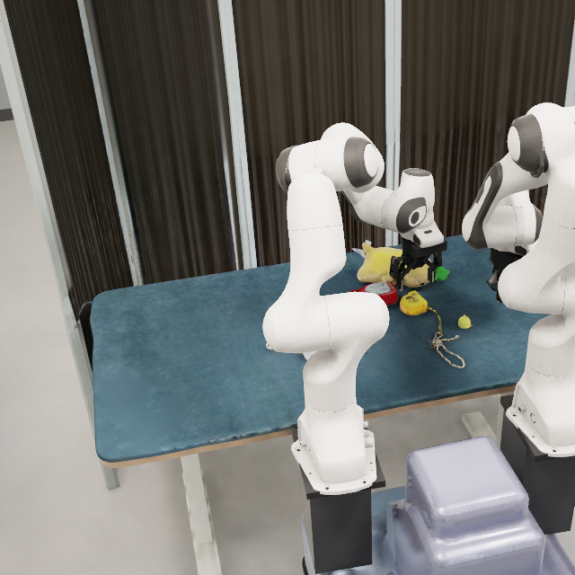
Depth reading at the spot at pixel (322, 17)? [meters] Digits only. 2.35
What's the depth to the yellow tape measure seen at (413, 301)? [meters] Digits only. 2.31
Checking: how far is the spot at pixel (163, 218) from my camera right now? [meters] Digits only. 2.76
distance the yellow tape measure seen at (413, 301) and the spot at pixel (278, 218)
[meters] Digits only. 0.54
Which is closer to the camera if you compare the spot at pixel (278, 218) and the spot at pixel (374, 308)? spot at pixel (374, 308)
